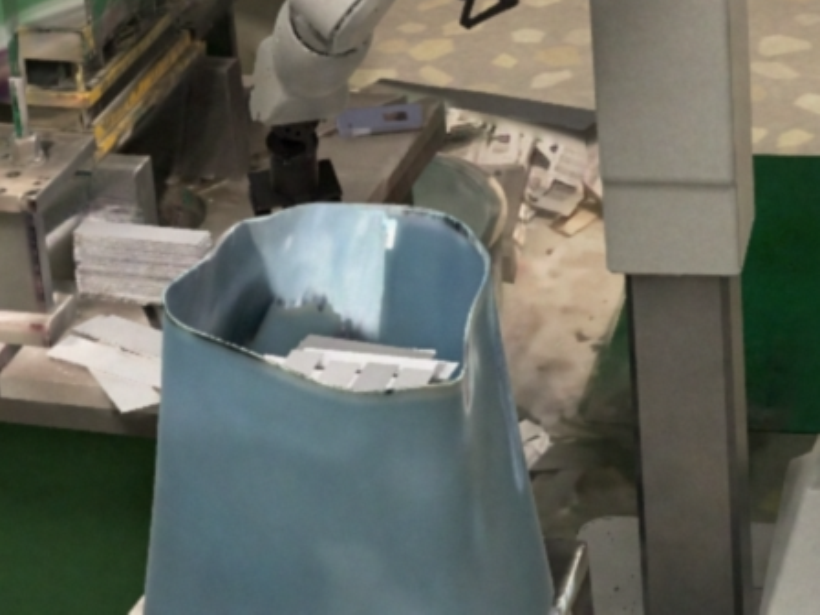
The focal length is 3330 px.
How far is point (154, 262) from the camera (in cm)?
392.2
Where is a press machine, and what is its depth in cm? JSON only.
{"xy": [68, 48], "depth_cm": 392.0}
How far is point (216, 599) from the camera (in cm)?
340.0
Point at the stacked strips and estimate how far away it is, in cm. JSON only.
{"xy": [172, 237], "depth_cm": 391.3}
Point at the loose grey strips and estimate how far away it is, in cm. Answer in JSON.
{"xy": [118, 328], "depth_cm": 388.8}
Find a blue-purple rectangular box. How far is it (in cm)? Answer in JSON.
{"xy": [399, 112], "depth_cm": 436.4}
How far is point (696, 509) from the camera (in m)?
4.000
